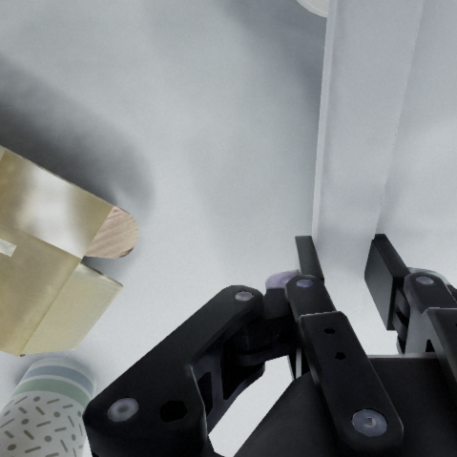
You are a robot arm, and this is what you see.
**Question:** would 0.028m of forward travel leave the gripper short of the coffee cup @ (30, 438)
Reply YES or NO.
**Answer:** YES

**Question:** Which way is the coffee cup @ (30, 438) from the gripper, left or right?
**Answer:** left

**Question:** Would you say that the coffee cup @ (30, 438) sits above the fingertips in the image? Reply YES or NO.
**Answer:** NO

